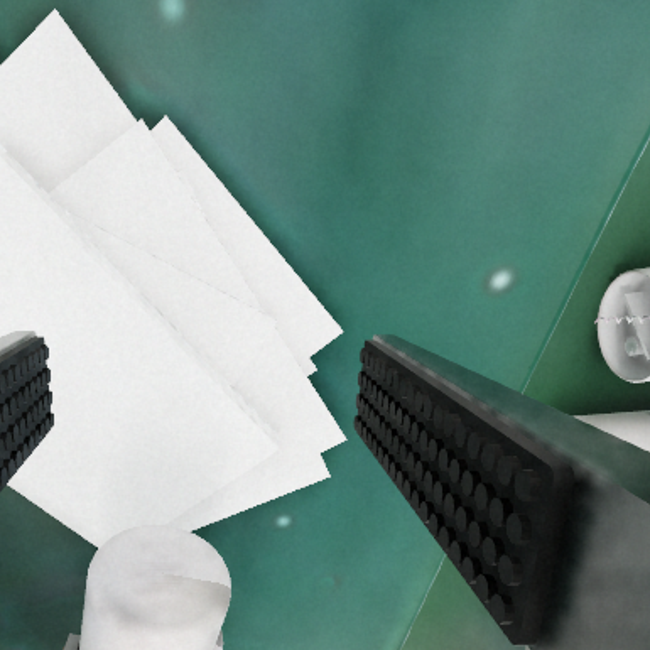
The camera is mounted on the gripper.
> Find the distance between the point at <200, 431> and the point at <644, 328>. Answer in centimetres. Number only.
18
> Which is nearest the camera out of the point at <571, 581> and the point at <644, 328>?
point at <571, 581>
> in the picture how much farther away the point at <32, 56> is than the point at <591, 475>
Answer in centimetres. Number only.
13
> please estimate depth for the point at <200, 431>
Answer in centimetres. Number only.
24
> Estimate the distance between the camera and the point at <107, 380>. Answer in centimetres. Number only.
22
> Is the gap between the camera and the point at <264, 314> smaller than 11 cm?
No
